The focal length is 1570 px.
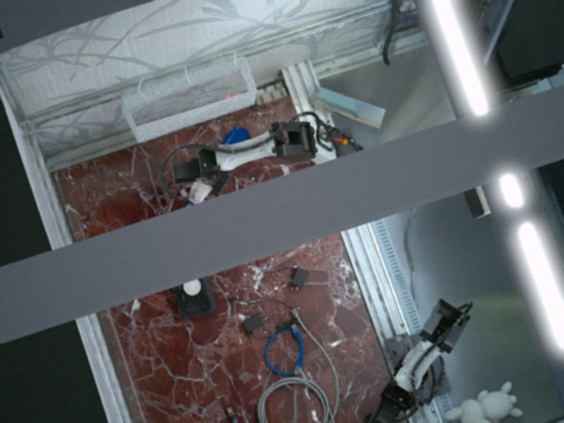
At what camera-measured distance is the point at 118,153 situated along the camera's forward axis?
14.473 feet

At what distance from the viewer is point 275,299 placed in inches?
171.38

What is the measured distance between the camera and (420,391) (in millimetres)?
4299

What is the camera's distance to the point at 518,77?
4.48m

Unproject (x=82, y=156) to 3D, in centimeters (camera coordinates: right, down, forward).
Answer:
(-56.7, -15.6, 446.5)

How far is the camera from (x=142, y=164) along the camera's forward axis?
4409 mm

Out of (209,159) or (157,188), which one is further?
(157,188)

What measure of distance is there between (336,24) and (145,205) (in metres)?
0.75

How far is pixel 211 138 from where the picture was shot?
443.4 cm

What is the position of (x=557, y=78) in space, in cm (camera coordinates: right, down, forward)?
(75.5, -36.4, 431.3)

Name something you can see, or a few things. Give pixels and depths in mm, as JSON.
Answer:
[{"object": "blue ethernet cable", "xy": [298, 337], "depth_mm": 4319}, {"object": "grey ethernet cable", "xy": [325, 417], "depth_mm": 4283}, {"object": "white plush rabbit", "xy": [497, 405], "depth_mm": 4260}, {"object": "black power adapter", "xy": [299, 279], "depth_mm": 4340}, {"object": "white mesh basket", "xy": [238, 100], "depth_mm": 4133}, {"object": "light blue rectangular block", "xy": [338, 107], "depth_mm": 4428}]

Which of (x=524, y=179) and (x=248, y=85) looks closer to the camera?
(x=524, y=179)

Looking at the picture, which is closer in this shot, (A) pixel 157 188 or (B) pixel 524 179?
(B) pixel 524 179

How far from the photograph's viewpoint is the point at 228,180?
4283 millimetres

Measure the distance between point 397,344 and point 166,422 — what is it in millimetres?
666

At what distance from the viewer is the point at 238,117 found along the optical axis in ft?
14.60

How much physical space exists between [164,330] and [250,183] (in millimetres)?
476

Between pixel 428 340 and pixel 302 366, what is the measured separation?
1.589 feet
